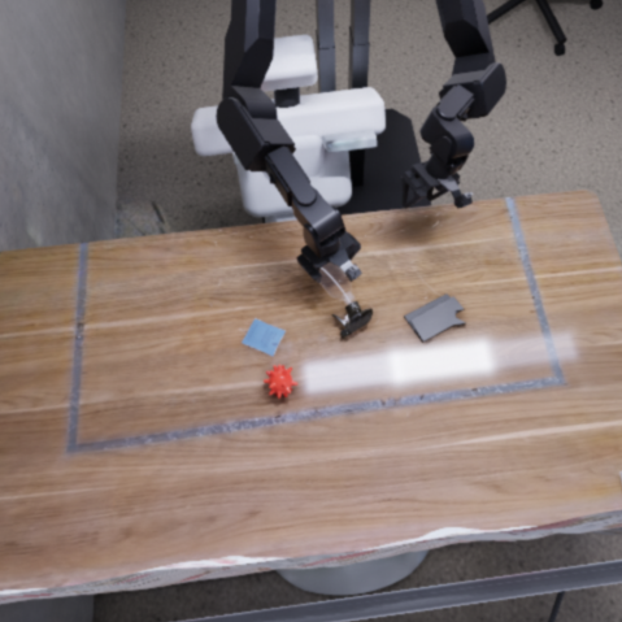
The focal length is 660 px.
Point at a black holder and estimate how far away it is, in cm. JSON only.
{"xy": [431, 325], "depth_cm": 145.5}
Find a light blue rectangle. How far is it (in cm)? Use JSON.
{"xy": [270, 336], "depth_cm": 146.0}
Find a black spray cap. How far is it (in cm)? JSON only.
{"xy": [353, 316], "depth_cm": 145.1}
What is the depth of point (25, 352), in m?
1.462
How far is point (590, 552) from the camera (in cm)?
202.2
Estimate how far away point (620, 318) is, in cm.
146.4
